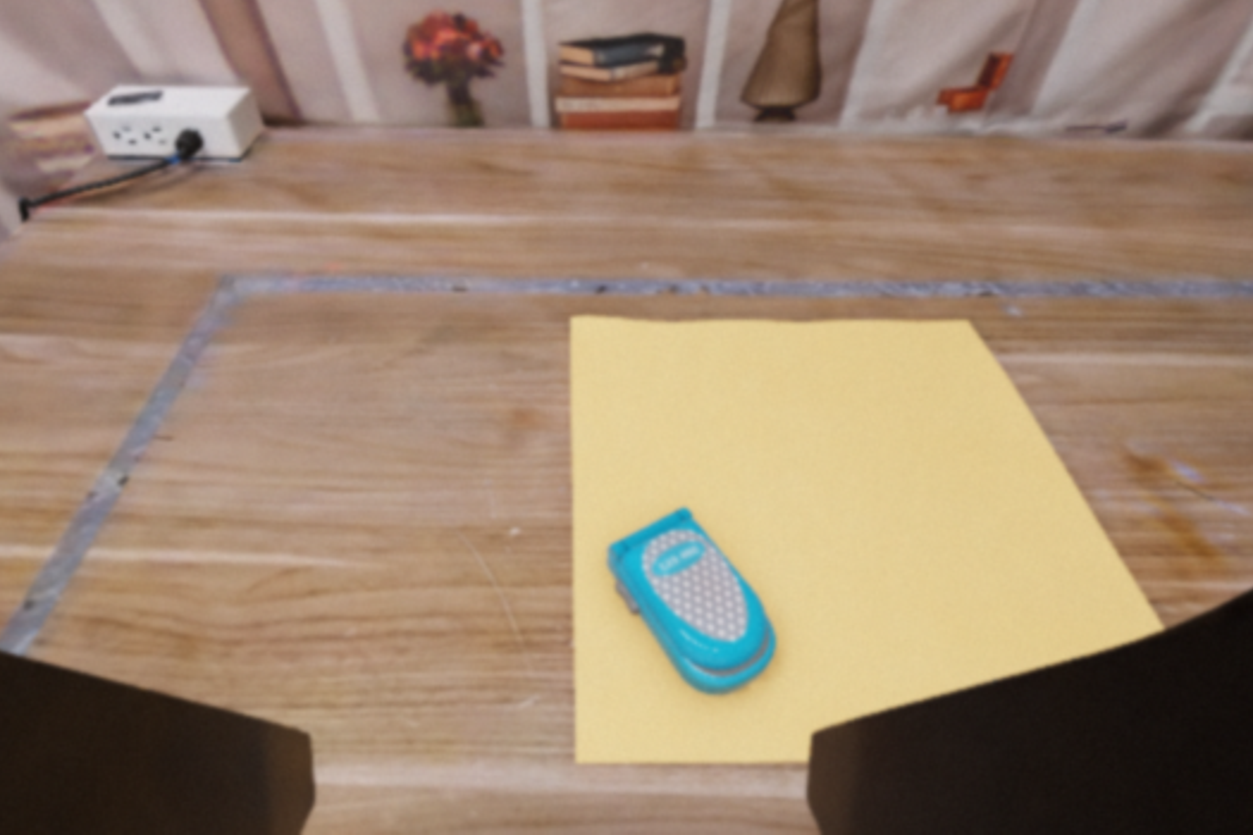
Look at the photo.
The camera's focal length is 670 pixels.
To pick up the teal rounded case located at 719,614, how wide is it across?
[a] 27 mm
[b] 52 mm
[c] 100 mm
b
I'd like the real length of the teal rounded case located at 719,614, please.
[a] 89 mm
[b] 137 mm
a
